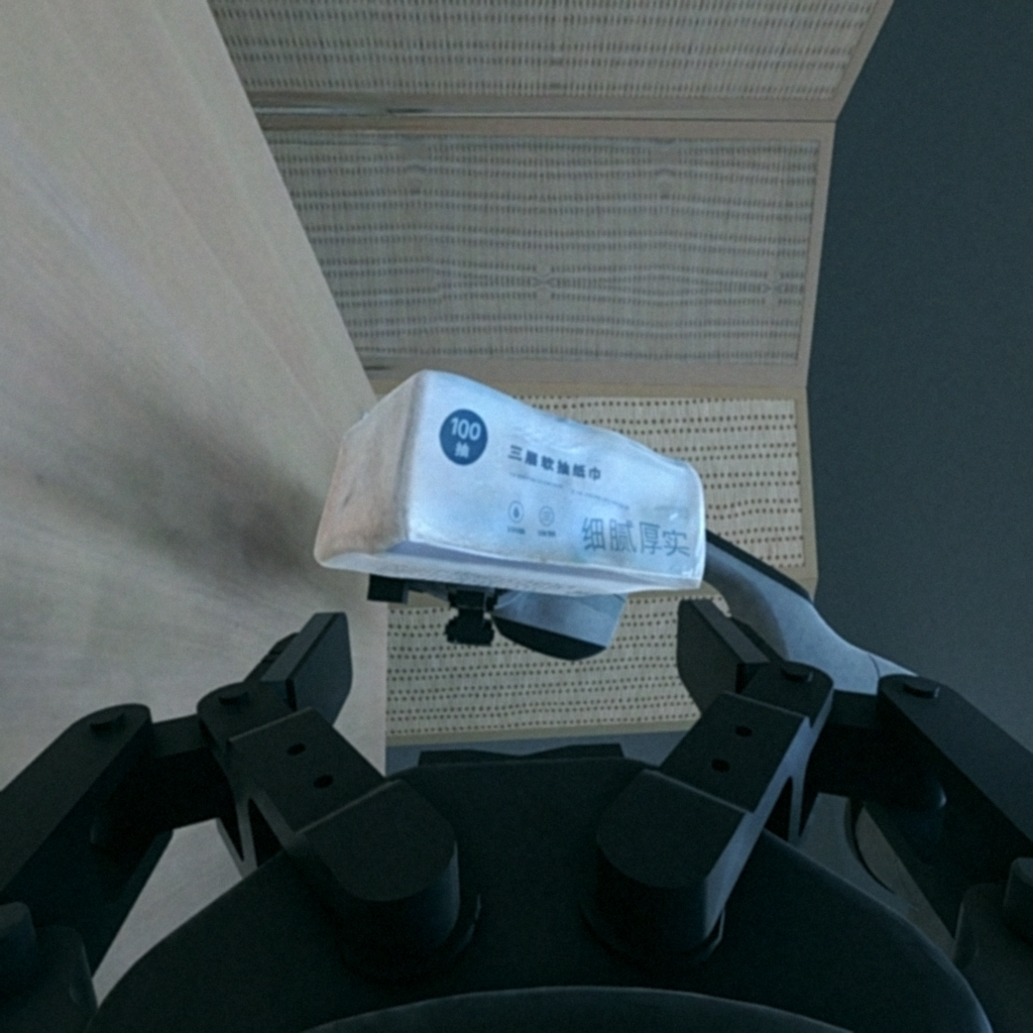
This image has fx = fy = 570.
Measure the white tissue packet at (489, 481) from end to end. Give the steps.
True size ~ 16.5 cm
Edges: (337, 465), (704, 505)
Apparent size = sqrt((704 - 337)**2 + (505 - 465)**2) = 369 px
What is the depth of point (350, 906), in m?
0.053
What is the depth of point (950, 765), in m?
0.079
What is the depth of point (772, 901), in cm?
6.0
